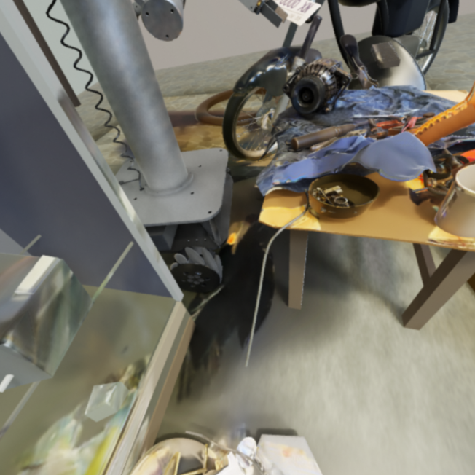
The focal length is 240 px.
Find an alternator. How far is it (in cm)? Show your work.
Pixel: (324, 82)
Edges: (295, 68), (337, 100)
Span in pixels = √((337 − 295)² + (100 − 68)²) = 53 px
Physical span ≈ 15.3 cm
Distance from the camera = focal length × physical span / span in pixels = 240 × 15.3 / 53 = 69.3 cm
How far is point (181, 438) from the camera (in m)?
0.587
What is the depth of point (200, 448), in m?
0.584
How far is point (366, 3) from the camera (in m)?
1.316
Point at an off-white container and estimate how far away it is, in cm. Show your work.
Pixel: (471, 210)
Edges: (474, 164), (474, 237)
Span in pixels = 237 − 164 = 73 px
Physical span ≈ 11.2 cm
Distance from the camera = focal length × physical span / span in pixels = 240 × 11.2 / 73 = 36.8 cm
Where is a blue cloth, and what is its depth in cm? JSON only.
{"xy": [397, 154], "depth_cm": 40.0}
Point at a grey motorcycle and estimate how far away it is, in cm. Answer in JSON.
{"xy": [378, 52], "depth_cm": 113.8}
